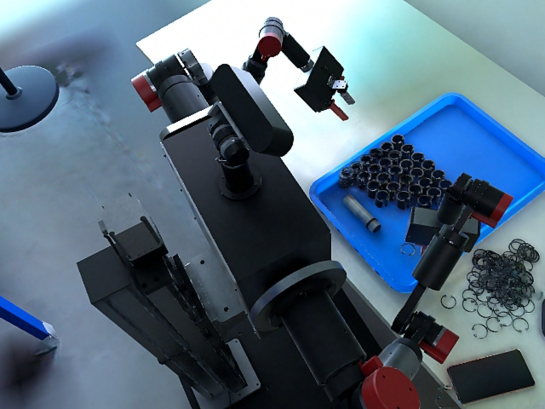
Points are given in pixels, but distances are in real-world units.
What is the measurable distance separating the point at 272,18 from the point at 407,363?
2.659 ft

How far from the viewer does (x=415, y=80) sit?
1561mm

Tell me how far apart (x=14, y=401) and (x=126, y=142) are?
1205mm

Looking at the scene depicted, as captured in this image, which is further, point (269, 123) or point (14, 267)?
point (14, 267)

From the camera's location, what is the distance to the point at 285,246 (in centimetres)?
75.0

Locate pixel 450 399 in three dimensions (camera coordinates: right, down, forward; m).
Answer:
(0.612, 0.671, 1.777)

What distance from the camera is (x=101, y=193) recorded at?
7.708ft

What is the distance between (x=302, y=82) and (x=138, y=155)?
4.517 ft

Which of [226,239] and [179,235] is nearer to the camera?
[226,239]

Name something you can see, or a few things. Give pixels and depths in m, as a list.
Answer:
- metal cylinder [370,225]: 1.299 m

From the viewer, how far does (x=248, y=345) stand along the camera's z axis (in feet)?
5.34

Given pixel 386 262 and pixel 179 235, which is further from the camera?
pixel 179 235

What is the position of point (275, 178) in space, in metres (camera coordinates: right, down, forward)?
(0.005, -0.041, 0.811)

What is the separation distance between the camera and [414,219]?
1.07 metres

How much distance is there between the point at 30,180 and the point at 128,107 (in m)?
0.58

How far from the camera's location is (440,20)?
1.77m

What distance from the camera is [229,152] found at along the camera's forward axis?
0.69 meters

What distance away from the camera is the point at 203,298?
103.3 cm
